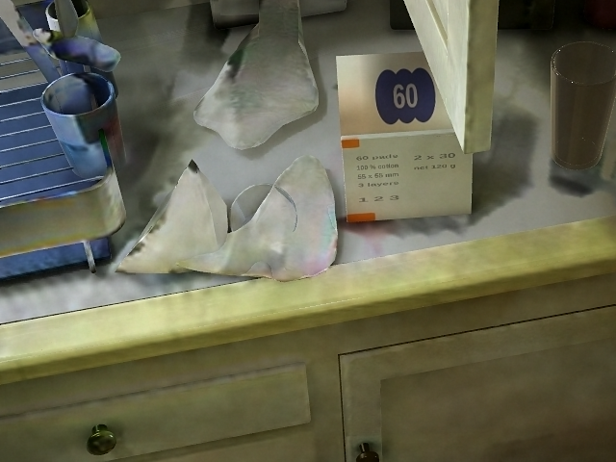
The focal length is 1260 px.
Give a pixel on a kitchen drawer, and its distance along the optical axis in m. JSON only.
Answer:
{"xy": [214, 410], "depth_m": 1.370}

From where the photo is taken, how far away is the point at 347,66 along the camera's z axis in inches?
49.69

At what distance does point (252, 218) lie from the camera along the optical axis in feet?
4.295

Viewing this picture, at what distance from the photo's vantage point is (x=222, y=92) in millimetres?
1440

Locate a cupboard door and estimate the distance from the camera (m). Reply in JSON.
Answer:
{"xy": [366, 446], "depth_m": 1.468}

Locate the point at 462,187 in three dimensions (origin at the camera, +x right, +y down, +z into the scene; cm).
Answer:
(15.9, -4.5, 129.6)

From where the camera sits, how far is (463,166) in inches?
50.23

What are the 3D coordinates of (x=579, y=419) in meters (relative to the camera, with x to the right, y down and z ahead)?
(0.329, 0.228, 1.519)

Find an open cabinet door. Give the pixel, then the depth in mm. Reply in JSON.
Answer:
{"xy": [471, 49], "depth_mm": 834}

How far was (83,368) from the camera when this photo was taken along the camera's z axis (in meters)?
1.242

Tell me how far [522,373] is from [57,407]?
52.0 centimetres

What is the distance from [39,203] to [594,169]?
590mm

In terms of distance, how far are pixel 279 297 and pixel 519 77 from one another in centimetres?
43.3

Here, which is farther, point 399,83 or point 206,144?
point 206,144

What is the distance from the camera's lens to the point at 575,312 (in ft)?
4.488

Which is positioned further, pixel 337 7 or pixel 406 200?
pixel 337 7

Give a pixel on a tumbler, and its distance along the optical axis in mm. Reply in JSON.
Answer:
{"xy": [586, 70], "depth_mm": 1333}

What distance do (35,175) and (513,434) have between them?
64.6 cm

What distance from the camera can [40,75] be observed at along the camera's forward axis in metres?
1.533

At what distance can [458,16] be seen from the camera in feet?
2.767
